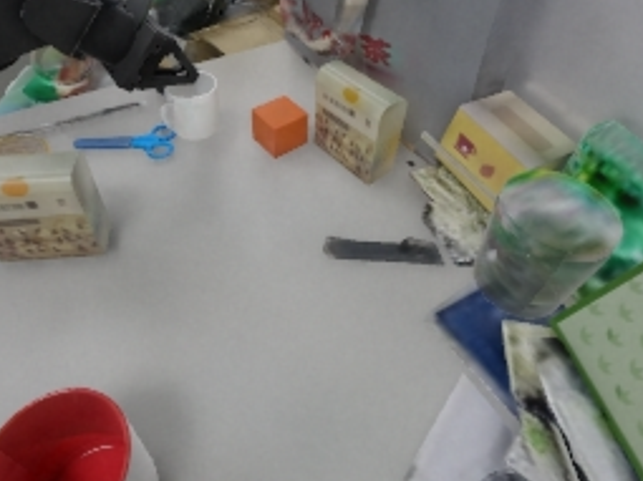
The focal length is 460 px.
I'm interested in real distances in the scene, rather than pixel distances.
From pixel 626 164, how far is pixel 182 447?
42.8 cm

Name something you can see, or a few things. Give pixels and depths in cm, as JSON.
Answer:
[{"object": "clear jar", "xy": [553, 253], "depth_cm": 36.4}, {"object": "white cup", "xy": [200, 109], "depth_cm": 47.6}, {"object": "grey bag", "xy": [356, 16], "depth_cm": 43.4}]

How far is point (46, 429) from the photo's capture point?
0.308m

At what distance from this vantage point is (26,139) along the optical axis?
513mm

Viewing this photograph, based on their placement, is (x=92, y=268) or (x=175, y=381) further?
(x=92, y=268)

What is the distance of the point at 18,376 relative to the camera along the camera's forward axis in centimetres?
38.4

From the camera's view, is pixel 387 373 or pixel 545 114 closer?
pixel 387 373

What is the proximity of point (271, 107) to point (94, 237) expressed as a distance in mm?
251

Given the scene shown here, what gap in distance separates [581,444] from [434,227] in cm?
21.2

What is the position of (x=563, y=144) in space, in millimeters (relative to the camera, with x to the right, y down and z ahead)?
(236, -100, 459)

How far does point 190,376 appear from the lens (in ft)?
1.301

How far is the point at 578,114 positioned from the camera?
482 millimetres

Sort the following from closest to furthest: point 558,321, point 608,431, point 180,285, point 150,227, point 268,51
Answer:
point 608,431
point 558,321
point 180,285
point 150,227
point 268,51

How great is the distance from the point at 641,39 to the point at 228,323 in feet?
1.461

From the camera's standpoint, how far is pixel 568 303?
46.5 cm

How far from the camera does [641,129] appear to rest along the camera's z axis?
0.440 m

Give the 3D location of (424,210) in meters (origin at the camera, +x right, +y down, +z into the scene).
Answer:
(0.110, -0.039, 0.510)

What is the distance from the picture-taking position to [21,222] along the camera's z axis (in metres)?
0.395
